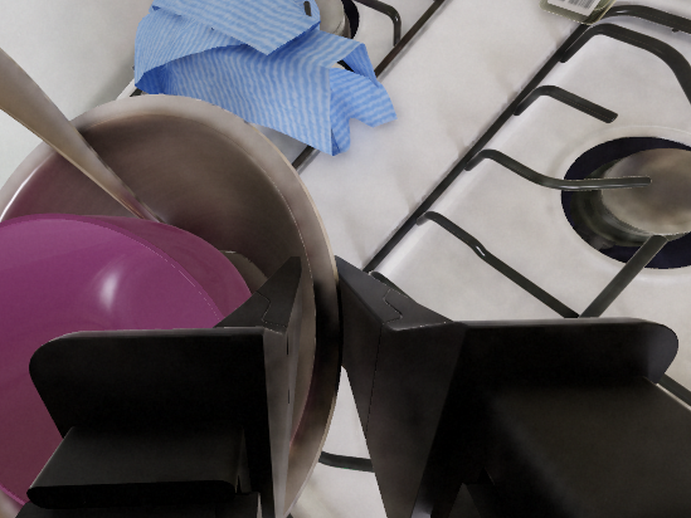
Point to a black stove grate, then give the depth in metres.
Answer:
(574, 45), 0.237 metres

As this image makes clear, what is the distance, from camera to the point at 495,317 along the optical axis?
24.6 cm

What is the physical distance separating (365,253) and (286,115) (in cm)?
12.0

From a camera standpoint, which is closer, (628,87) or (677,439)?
(677,439)

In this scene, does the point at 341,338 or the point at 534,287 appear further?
the point at 534,287

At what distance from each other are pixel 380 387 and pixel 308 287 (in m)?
0.102

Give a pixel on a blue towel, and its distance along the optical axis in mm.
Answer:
(237, 19), 167 mm

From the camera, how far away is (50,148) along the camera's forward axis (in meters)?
0.100

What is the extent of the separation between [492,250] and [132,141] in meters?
0.258

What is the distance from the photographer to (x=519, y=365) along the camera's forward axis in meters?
0.043

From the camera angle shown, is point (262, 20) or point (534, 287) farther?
point (534, 287)

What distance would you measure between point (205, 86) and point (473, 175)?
0.229 metres

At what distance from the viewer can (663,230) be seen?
0.236 meters

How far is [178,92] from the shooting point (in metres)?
0.206

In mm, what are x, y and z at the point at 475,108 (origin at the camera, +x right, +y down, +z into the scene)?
(97, -124, 245)

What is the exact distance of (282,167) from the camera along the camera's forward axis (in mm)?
88

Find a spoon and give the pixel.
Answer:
(24, 98)

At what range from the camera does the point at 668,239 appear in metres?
0.253

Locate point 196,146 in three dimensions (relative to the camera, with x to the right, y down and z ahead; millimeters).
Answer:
(-74, -55, 121)

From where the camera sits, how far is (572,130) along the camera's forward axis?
0.263 meters
